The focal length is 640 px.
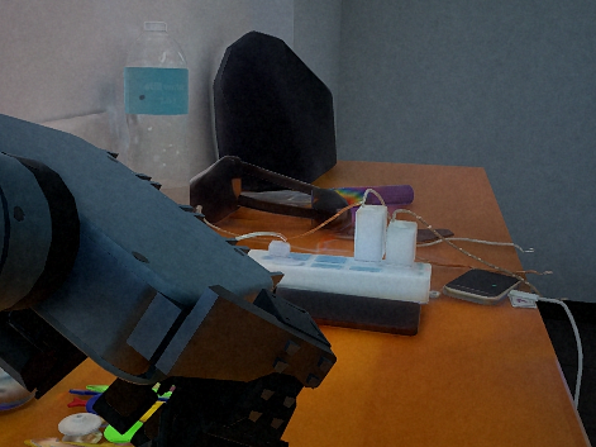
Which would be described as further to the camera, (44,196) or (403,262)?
(403,262)

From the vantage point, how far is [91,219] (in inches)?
6.71

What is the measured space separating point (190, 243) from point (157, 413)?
4.98 inches

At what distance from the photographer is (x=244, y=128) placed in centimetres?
132.2

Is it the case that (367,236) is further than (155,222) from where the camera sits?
Yes

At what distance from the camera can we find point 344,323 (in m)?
0.588

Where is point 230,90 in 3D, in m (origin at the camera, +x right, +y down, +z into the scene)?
(-0.139, -0.276, 1.319)

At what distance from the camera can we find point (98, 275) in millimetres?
165

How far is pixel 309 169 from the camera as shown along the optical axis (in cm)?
143.4

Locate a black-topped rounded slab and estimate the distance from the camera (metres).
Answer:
[475,281], 0.717 metres

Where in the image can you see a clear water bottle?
[151,103]

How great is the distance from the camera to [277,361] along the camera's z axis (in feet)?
0.544

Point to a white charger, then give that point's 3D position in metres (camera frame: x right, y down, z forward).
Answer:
(396,255), at (0.106, 0.034, 0.688)

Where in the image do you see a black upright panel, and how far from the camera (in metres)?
(295, 118), 1.446 metres

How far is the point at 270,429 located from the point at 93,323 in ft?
0.185

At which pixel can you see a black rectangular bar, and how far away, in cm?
(404, 314), 60.9 cm

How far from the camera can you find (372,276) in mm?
665

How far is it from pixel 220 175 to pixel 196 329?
0.898 meters

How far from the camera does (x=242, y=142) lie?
52.01 inches

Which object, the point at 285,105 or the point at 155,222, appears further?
the point at 285,105

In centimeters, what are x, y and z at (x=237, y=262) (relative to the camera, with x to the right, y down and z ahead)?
(-2.2, 1.4, 22.9)

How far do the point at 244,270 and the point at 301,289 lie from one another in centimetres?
45.9

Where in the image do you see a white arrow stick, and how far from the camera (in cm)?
(55, 443), 35.9 cm
